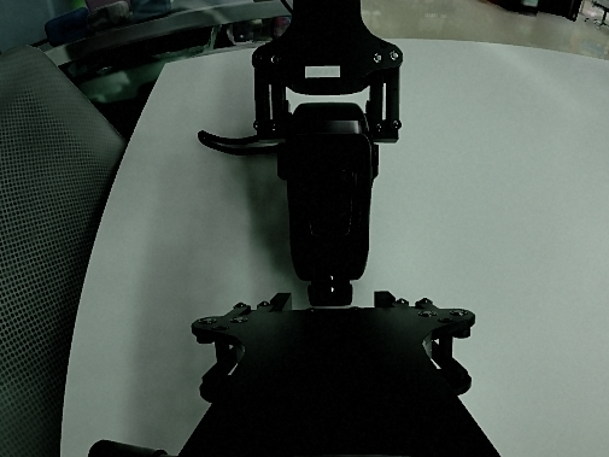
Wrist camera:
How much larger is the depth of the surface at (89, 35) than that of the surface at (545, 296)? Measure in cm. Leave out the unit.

64.8

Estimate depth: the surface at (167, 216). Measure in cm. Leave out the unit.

28.8

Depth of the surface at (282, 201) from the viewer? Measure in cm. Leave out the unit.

29.0

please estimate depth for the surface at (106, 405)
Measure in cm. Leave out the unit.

18.5

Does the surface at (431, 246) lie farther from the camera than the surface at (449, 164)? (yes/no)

no

